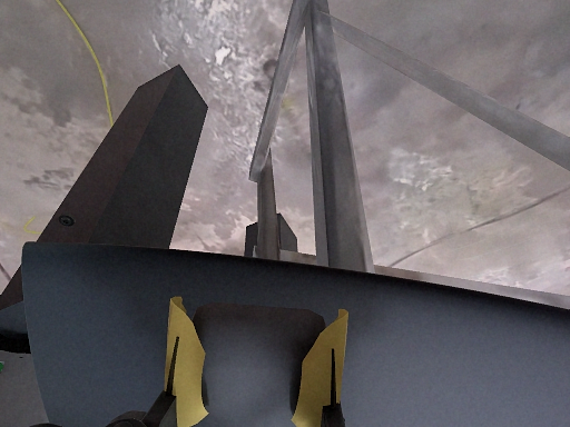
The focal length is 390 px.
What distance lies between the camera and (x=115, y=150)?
28.58 inches

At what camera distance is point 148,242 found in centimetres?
61.2

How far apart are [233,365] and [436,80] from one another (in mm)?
517

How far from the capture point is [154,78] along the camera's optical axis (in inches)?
40.34

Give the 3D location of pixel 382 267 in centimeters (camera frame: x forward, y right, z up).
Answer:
(77.6, 19.3, -10.7)

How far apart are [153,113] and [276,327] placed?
735 millimetres

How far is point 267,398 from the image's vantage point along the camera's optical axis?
0.14 m

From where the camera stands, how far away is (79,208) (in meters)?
0.60

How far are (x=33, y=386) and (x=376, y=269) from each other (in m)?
0.58

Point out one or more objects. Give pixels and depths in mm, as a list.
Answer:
- dark sanding block (274, 359): 135 mm

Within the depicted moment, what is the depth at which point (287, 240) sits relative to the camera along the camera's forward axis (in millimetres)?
1291

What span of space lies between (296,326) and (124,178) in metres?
0.55

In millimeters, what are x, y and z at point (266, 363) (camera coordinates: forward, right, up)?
(135, -6, -52)

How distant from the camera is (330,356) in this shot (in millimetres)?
132

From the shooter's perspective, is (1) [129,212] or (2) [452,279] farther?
(2) [452,279]

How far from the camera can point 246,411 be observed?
135 millimetres

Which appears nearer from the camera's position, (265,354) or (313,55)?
(265,354)

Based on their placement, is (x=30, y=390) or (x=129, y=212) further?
(x=129, y=212)
